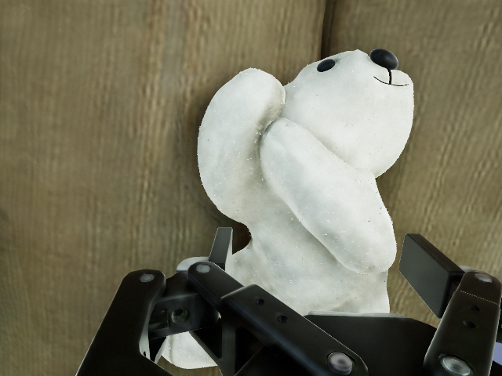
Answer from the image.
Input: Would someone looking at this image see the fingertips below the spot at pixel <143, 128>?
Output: Yes.
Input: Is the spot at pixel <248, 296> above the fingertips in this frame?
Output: No.
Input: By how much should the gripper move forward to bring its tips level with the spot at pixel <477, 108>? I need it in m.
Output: Projected onto the approach axis, the distance from the fingertips to the spot at pixel <477, 108> comes to 0.026 m.
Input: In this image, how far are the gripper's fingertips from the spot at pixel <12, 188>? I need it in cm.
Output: The gap from the gripper tips to the spot at pixel <12, 188> is around 16.7 cm.
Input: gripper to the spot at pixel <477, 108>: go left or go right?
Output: Horizontally, the spot at pixel <477, 108> is offset from the gripper to the right.
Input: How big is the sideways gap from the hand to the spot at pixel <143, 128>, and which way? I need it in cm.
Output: The horizontal offset in the image from the tool tip to the spot at pixel <143, 128> is 9.1 cm to the left.
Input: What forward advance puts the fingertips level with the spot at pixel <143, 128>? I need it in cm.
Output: Moving straight along its axis, the tool tip reaches the level of the spot at pixel <143, 128> after 1.4 cm.
